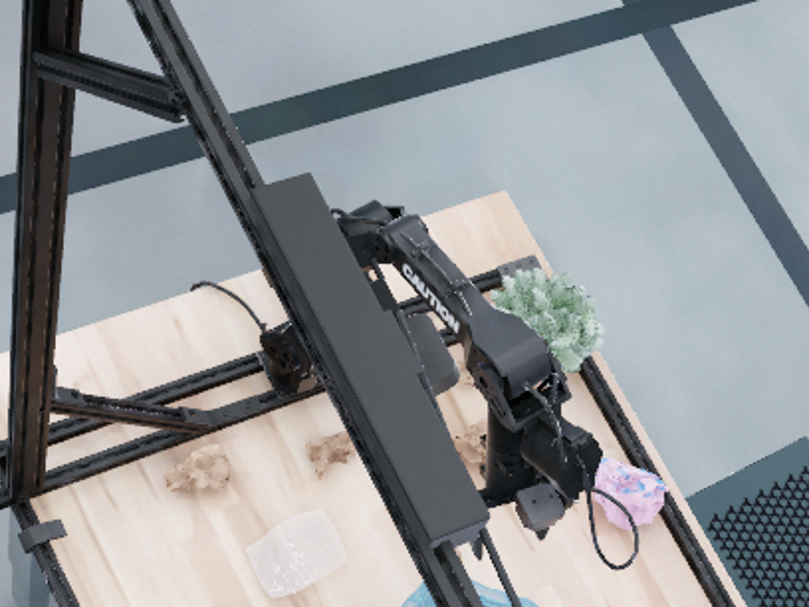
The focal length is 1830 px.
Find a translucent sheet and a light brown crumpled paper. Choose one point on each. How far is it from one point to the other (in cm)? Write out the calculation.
Translucent sheet: at (294, 556), depth ≈ 220.3 cm
Light brown crumpled paper: at (203, 469), depth ≈ 219.8 cm
Difference in the image plane ≈ 15.1 cm
Depth difference = 220.3 - 219.8 = 0.5 cm
Total distance = √(difference in the image plane² + depth difference²) = √(15.1² + 0.5²) = 15.1 cm
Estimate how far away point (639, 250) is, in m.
3.46
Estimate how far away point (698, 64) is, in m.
3.67
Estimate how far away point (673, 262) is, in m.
3.46
